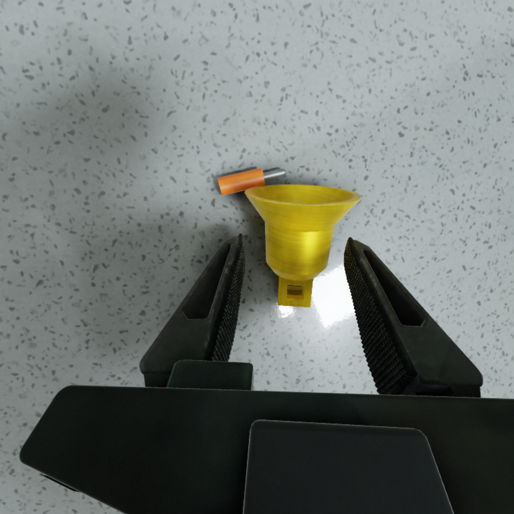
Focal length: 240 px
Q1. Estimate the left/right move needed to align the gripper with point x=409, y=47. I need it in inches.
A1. right by 2.5in

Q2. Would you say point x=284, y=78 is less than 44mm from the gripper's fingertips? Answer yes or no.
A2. no

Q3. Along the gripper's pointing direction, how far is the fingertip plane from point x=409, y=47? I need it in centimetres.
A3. 8.9cm

